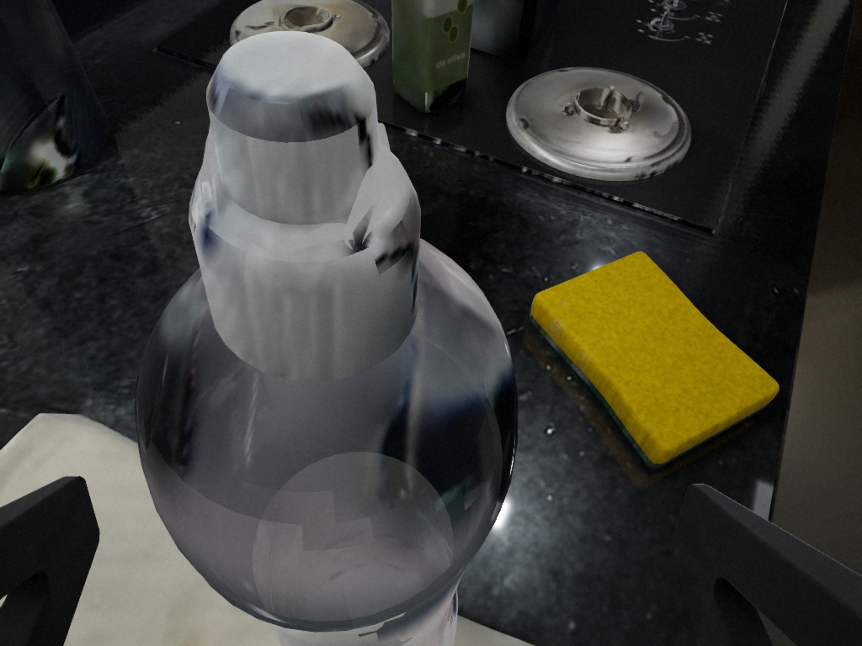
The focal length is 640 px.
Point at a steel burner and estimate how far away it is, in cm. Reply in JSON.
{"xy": [594, 141], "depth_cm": 44.8}
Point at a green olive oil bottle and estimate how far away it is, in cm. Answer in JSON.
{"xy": [440, 31], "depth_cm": 42.8}
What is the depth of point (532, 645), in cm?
25.4
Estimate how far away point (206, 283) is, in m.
0.08
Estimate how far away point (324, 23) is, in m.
0.52
